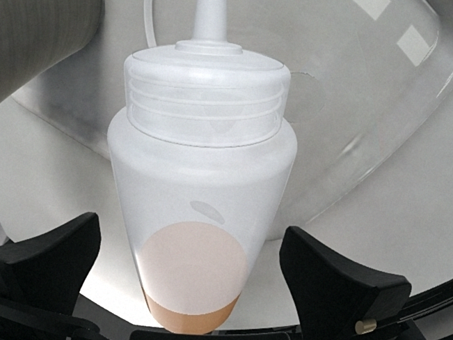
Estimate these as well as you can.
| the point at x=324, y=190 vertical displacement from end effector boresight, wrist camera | Up: 22 millimeters |
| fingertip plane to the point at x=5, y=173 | 165 millimeters |
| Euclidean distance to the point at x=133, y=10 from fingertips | 116 millimeters |
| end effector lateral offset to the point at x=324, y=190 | Right: 72 millimeters |
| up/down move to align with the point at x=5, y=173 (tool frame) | Down: 24 millimeters |
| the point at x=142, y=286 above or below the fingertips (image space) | Below |
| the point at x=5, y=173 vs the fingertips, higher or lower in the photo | Higher |
